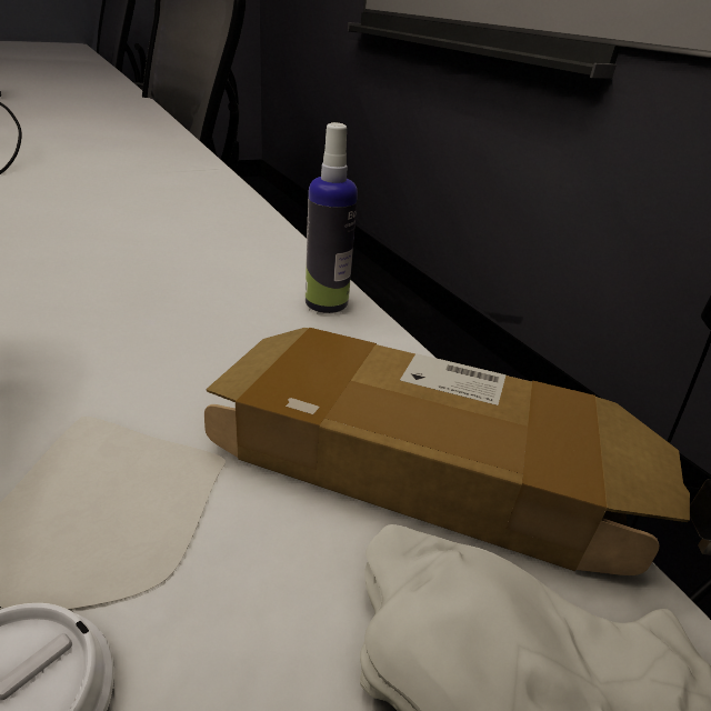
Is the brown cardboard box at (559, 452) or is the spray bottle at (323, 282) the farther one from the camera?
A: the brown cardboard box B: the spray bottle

B: the spray bottle

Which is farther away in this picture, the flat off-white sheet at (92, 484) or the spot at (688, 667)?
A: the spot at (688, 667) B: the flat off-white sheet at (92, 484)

B: the flat off-white sheet at (92, 484)

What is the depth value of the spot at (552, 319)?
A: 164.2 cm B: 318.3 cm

A: 164.2 cm

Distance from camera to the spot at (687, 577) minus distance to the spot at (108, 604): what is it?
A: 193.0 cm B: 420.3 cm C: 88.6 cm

C: 88.6 cm

